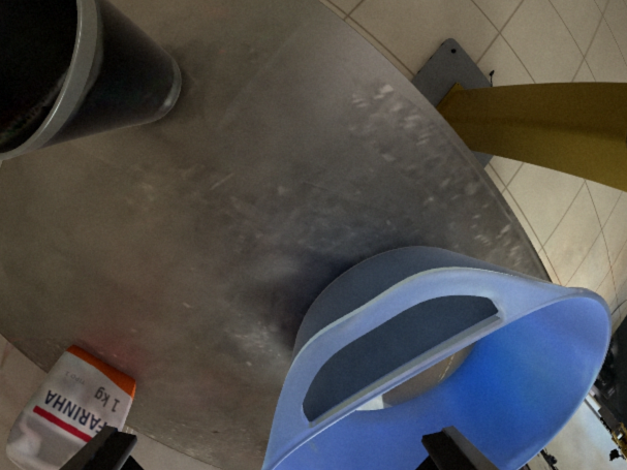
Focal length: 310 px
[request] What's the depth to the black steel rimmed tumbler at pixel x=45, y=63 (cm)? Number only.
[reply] 11.9
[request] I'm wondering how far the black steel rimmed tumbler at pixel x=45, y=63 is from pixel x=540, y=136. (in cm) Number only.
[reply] 79.9
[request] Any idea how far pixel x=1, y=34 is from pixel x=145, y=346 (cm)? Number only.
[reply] 33.6
